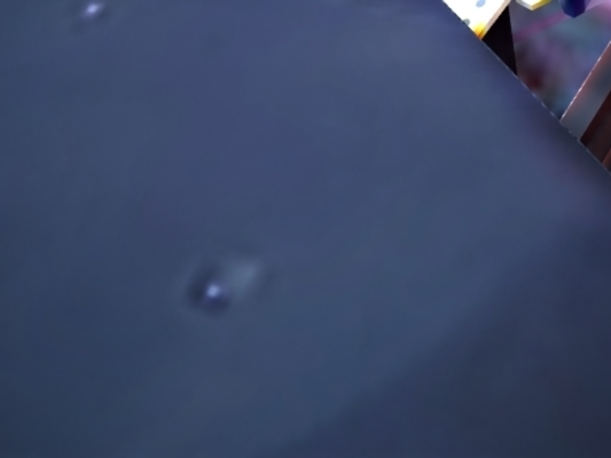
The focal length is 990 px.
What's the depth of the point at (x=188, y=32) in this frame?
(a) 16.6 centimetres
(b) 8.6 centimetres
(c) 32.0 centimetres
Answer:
(c) 32.0 centimetres
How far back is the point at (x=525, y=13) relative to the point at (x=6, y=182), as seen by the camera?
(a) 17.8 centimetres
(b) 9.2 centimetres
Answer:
(b) 9.2 centimetres
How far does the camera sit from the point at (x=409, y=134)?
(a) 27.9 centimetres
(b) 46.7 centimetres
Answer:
(a) 27.9 centimetres
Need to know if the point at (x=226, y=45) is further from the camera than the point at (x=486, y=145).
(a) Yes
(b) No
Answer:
(a) Yes
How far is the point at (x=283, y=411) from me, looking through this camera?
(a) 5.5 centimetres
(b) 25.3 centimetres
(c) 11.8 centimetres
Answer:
(b) 25.3 centimetres
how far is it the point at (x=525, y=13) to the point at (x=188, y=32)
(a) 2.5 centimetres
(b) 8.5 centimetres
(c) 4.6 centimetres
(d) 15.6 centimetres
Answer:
(d) 15.6 centimetres
